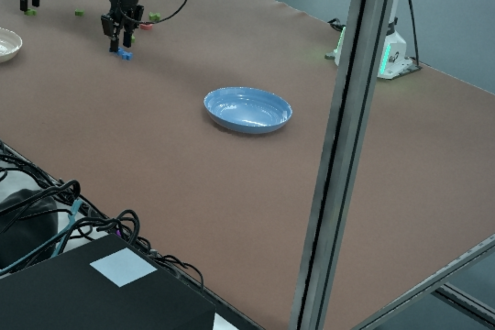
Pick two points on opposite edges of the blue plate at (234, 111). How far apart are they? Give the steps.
Physical size: about 19.6 cm
Edge pixels: (204, 104), (290, 116)
Apparent size = sqrt((290 - 204)^2 + (116 - 104)^2) = 87 px
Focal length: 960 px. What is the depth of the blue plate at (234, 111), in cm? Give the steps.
Depth = focal length * physical size / apparent size = 960 * 19.6 / 87 = 216.3 cm
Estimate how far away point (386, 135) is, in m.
2.18
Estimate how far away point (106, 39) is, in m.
2.49
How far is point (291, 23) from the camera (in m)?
2.75
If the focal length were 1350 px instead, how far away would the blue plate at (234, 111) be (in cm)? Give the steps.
Depth = focal length * physical size / apparent size = 1350 * 19.6 / 87 = 304.1 cm
